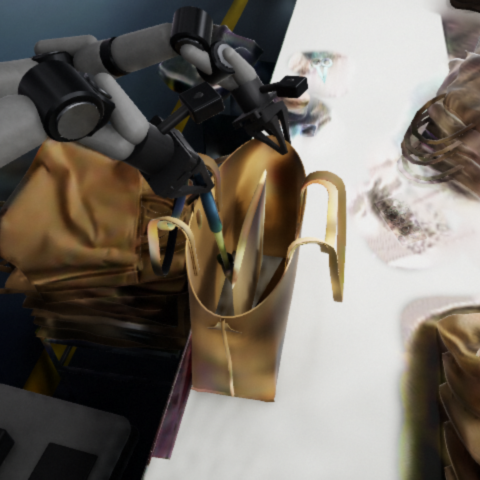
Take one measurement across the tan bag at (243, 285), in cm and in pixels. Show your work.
Actual size ≈ 46.3 cm
Opposite edges: (238, 396), (251, 139)
Size in pixels = √((251 − 238)² + (396 − 139)²) = 257 px
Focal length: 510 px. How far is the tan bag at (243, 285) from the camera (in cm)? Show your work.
Depth = focal length × actual size / size in pixels = 510 × 46.3 / 257 = 91.9 cm
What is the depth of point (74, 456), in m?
1.439
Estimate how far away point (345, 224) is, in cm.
89.3
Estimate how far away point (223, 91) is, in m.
2.070
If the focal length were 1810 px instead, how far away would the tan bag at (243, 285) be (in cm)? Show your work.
Depth = focal length × actual size / size in pixels = 1810 × 46.3 / 257 = 326.1 cm
